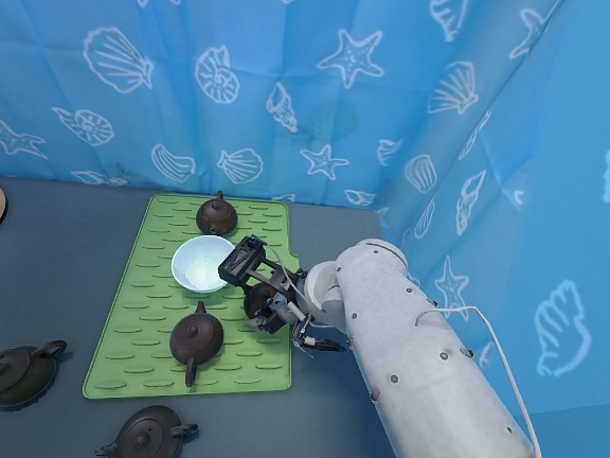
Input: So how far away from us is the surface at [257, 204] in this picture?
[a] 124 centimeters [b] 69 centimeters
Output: b
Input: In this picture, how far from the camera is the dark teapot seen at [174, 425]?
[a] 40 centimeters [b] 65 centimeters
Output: a
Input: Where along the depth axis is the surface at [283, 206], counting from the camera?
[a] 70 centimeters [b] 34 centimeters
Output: a
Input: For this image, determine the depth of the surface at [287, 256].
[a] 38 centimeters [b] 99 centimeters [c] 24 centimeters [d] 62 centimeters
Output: d
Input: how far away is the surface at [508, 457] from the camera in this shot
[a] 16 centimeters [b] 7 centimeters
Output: a
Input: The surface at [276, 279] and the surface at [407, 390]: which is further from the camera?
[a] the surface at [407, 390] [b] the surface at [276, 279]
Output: b
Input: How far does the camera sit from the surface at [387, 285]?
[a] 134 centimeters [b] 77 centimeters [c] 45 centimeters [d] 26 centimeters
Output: d
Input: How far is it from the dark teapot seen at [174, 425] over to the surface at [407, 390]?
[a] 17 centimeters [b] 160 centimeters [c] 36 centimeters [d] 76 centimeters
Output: c
